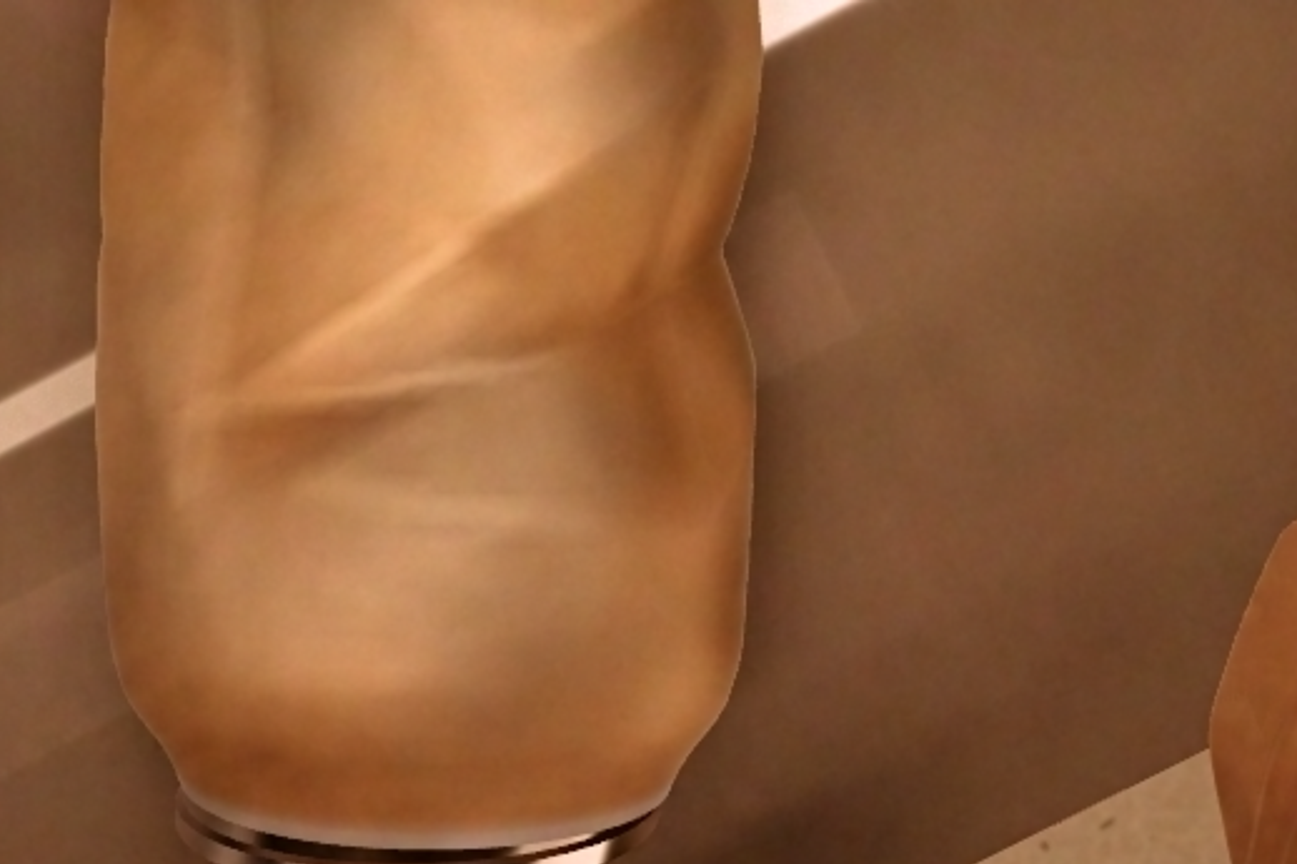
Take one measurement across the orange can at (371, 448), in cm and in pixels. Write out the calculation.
Physical span: about 6.4 cm
Edge pixels: (97, 448), (753, 448)
Apparent span = 753 - 97 = 656 px
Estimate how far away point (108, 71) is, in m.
0.125
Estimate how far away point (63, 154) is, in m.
0.166
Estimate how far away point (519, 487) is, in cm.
10.7
